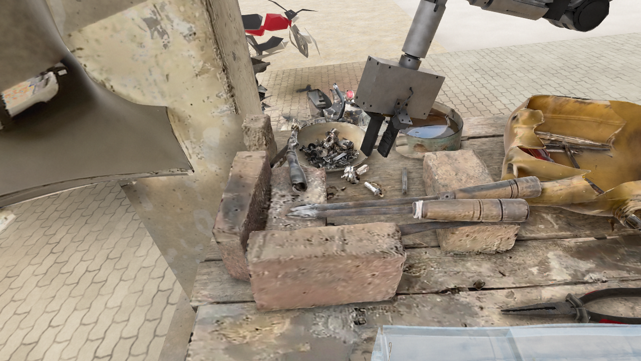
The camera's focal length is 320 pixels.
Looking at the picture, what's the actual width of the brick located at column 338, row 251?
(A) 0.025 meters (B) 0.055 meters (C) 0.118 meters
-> C
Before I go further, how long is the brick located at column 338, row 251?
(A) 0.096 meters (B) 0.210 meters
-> B
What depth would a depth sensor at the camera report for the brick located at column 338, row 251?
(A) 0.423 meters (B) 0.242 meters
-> A
